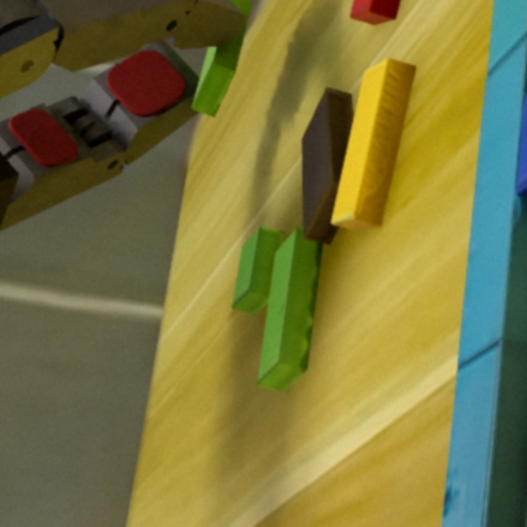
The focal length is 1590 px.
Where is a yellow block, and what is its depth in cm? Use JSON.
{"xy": [365, 153], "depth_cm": 55.8}
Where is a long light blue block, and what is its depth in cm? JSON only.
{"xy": [492, 304], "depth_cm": 40.9}
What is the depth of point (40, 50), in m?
0.603
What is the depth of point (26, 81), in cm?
61.3
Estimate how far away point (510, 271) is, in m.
0.406
